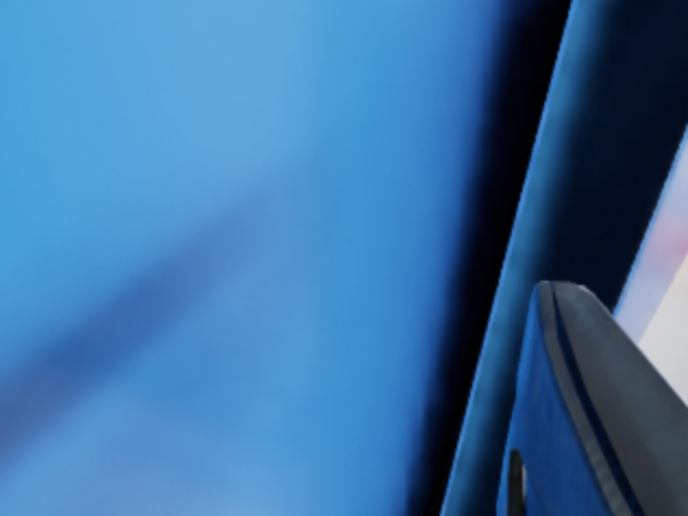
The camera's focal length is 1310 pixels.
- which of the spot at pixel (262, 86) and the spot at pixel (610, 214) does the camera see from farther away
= spot at pixel (610, 214)
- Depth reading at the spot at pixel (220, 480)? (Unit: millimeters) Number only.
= 128
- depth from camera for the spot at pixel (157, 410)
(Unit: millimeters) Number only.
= 107
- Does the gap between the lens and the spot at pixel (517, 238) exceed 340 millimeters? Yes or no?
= no
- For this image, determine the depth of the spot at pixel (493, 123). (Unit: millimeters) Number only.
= 179
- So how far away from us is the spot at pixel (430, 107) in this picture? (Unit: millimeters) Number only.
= 148
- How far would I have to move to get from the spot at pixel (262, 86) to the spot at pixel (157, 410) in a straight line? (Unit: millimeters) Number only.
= 28
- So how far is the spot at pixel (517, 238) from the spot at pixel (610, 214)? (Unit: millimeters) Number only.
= 81
